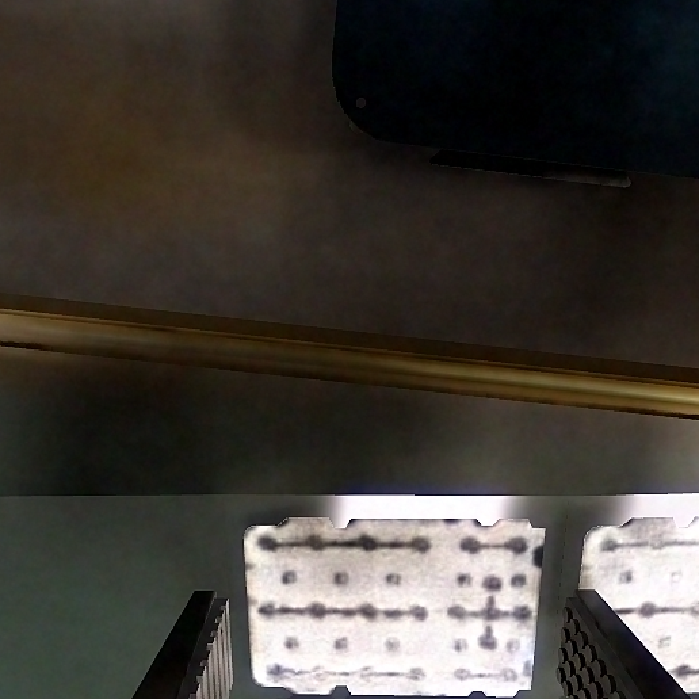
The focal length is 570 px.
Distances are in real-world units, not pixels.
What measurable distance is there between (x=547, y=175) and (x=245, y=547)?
736 millimetres

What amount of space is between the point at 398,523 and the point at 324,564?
20 millimetres

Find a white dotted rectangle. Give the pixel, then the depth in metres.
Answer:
[408,600], 0.131 metres

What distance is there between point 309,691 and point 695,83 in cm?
71.6

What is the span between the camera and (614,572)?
0.130 m

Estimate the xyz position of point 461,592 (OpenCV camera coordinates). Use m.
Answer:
(0.027, 0.058, 0.130)

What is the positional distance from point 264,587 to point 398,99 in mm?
591

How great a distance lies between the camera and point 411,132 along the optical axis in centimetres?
62.9

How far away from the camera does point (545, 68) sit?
0.620 metres

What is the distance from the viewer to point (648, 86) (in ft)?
2.048

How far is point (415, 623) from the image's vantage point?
132 millimetres

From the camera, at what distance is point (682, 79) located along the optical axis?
623mm

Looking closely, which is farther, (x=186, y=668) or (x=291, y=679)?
(x=291, y=679)

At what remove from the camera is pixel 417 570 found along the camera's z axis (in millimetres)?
130

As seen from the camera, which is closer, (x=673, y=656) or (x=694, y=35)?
(x=673, y=656)

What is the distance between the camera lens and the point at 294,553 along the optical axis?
0.129 m

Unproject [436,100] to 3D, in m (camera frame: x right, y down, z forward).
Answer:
(0.092, -0.261, 0.624)

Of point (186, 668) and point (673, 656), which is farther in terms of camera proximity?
point (673, 656)
